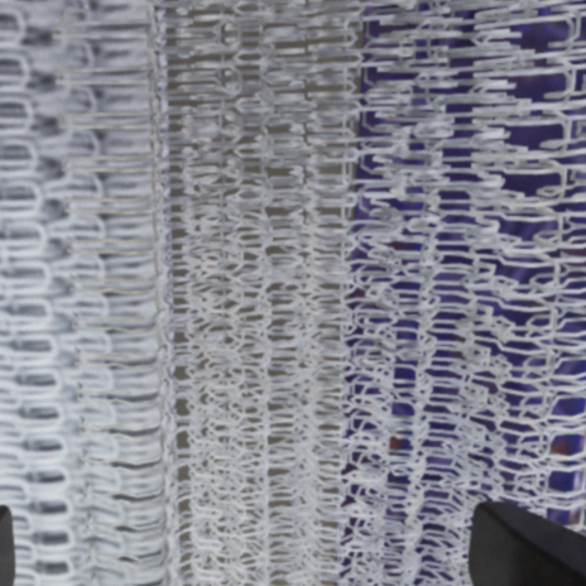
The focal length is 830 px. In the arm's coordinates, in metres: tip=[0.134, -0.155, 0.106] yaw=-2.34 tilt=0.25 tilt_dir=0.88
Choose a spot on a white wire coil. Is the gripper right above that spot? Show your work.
White wire coil: pixel (105, 169)
Going straight down, the gripper lands at: (301, 369)
Gap right in the image ≈ -0.041 m
Gap up in the image ≈ 0.040 m
Image right, in the arm's axes = (cos(yaw), sin(yaw)) = (cos(-2.34), sin(-2.34)) = (-0.696, -0.718)
Image up, in the arm's axes = (-sin(yaw), cos(yaw)) = (0.718, -0.696)
Move = gap right × image right + gap up × image up = -0.041 × (-0.696, -0.718) + 0.040 × (0.718, -0.696) = (0.057, 0.002) m
Goal = tip + move = (0.134, -0.155) + (0.057, 0.002) = (0.191, -0.153) m
Distance to move = √(0.057² + 0.002²) = 0.057 m
Lined up (within 0.02 m)? 0.057 ≥ 0.02, so no
